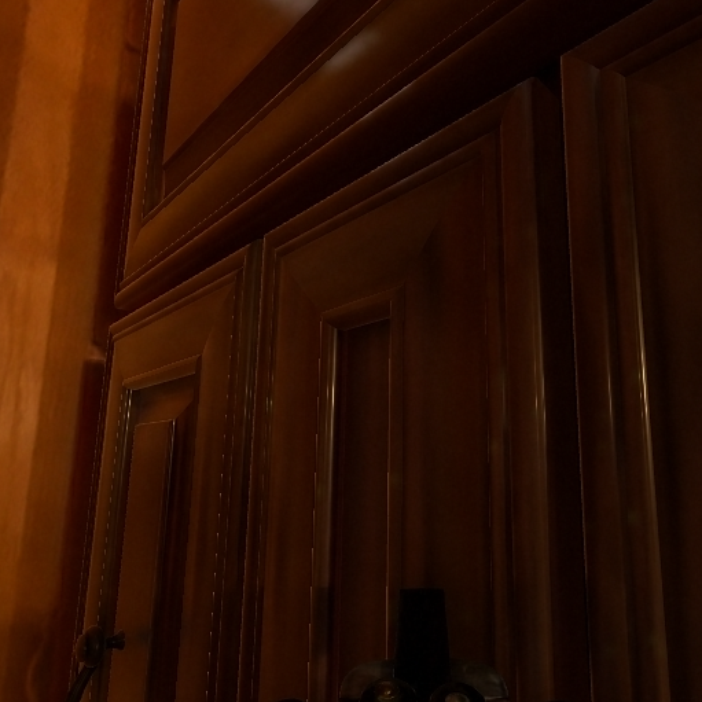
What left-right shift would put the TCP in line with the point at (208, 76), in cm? 14.1 centimetres to the left.
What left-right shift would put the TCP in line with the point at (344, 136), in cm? 3.2 centimetres to the left.
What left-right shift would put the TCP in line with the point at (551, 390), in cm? 3.6 centimetres to the right.
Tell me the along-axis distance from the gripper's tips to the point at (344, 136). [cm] Roughly 10.2 centimetres.
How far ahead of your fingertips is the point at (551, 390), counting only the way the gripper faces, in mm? Roughly 5 millimetres.
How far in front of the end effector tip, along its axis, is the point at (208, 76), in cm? Roughly 24.5 centimetres.
